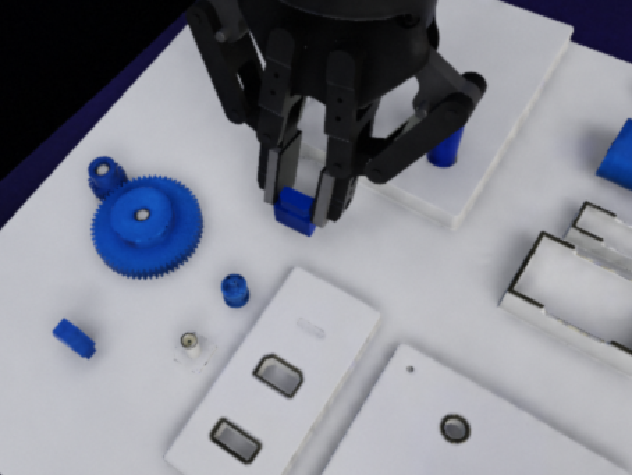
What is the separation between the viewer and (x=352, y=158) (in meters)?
0.313

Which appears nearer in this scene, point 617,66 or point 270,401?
point 270,401

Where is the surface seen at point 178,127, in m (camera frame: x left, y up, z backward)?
(0.084, 0.067, -0.419)

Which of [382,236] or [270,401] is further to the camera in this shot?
[382,236]

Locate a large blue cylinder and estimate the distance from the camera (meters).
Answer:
(629, 162), 0.371 meters

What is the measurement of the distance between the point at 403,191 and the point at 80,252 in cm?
18.1

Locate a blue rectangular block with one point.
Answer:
[287, 206]

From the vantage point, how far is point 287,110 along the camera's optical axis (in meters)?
0.312

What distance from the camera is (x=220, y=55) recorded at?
30.6cm

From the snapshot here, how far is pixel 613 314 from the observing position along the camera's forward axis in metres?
0.360

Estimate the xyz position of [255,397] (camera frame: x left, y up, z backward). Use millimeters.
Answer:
(29, -76, -334)

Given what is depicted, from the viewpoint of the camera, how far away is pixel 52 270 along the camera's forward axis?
375 mm

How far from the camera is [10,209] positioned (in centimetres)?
40.1

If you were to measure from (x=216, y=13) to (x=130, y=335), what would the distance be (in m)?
0.169

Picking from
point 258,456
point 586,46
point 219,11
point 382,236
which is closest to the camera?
point 219,11

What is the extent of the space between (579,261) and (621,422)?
7.6cm

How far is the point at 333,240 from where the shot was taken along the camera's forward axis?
15.04 inches

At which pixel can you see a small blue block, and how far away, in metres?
(71, 330), 0.332 metres

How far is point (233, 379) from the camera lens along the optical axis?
33.8cm

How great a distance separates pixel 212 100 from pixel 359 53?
0.176m
